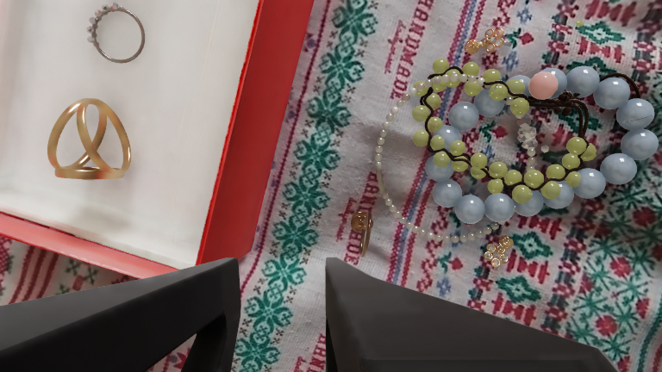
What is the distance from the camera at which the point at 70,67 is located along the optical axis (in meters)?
0.163

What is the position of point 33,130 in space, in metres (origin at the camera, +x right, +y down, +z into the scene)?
(-0.108, -0.020, 0.167)

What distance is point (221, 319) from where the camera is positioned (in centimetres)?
9.4

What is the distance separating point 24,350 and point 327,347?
63mm

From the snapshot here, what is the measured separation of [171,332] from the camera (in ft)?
0.216

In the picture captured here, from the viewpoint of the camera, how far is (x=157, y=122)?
16.2cm

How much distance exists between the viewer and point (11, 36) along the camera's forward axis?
0.157 metres

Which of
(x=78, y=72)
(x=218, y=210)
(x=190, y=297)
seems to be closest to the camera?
(x=190, y=297)

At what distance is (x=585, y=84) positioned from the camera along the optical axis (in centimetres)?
16.5

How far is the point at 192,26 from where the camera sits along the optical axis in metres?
0.157

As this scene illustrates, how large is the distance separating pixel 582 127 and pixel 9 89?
204 mm

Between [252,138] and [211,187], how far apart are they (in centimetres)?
2.4

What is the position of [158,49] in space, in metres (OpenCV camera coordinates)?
(-0.059, -0.047, 0.159)

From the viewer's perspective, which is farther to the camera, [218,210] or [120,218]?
[120,218]

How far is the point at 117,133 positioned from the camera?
0.164 m

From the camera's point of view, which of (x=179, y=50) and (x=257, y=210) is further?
(x=257, y=210)

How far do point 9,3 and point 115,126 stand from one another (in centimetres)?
5.1
